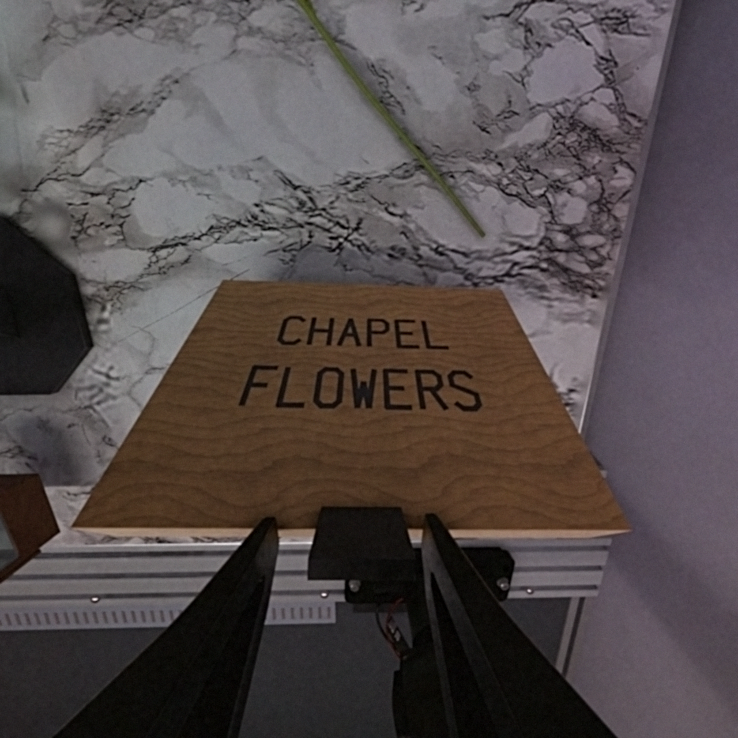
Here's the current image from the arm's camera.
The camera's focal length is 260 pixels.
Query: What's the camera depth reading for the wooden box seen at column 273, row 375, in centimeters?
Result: 13.2 centimetres
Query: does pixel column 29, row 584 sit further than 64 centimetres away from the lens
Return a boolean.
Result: false
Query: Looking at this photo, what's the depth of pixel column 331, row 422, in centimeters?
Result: 11.7 centimetres
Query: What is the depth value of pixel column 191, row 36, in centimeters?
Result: 18.8 centimetres
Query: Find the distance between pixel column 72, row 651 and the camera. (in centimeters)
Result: 33.3 centimetres
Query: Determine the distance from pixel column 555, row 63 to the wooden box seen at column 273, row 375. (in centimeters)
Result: 31.1 centimetres
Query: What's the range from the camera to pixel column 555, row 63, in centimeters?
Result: 19.8 centimetres
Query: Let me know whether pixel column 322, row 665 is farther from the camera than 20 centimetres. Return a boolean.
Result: true
